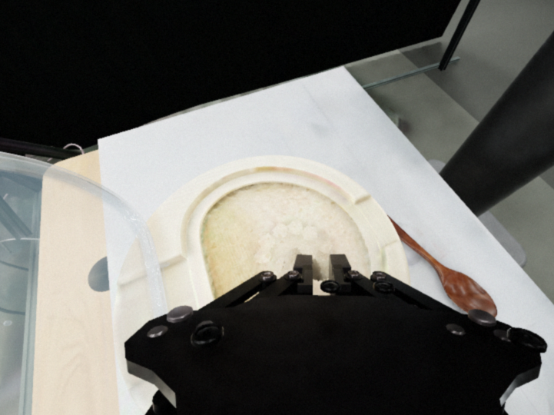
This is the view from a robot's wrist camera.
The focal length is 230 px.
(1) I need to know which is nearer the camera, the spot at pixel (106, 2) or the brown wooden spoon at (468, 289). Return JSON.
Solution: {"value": "brown wooden spoon at (468, 289)"}
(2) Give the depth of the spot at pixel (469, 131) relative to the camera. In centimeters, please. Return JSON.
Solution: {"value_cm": 119.7}
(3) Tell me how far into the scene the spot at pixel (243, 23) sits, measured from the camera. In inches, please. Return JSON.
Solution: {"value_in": 47.6}
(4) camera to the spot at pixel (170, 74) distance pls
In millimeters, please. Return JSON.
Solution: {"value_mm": 1317}
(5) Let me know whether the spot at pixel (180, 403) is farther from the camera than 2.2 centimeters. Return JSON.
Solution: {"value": true}
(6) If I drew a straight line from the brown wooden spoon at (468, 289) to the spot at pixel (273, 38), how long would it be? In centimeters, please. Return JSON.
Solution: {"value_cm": 148.9}
